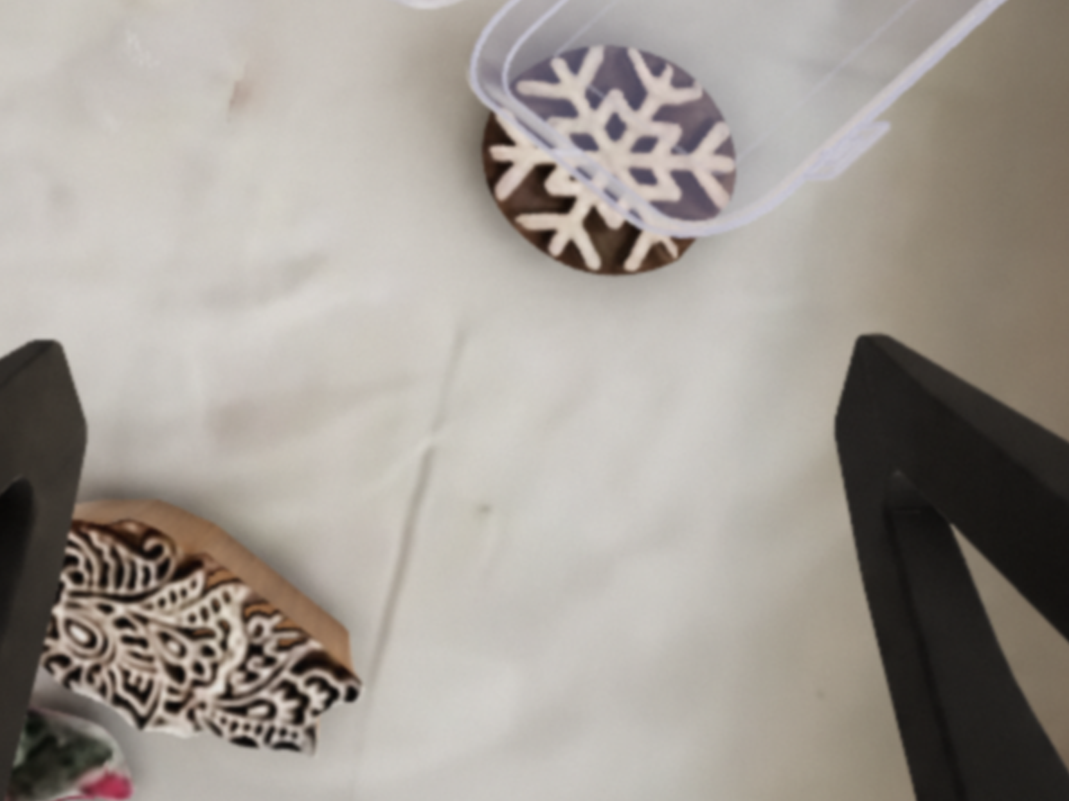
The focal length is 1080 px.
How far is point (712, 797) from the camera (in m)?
0.294
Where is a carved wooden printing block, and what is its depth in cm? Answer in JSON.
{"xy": [147, 628], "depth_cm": 25.7}
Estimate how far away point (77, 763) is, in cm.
27.7
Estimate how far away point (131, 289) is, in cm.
28.4
